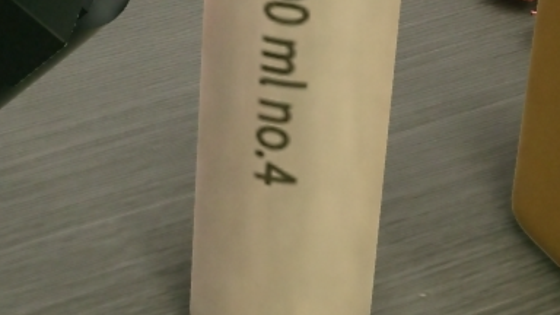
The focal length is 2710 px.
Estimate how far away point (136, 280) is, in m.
0.907
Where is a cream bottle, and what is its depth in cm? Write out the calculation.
Pixel: (328, 86)
Edges: (198, 122), (387, 134)
Size in pixels = sqrt((387 - 198)**2 + (134 - 122)**2) = 189 px
True size ~ 5.8 cm
Distance from the camera = focal length * true size / size in pixels = 2710 * 5.8 / 189 = 83.2 cm
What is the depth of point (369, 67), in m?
0.803
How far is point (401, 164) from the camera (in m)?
0.967
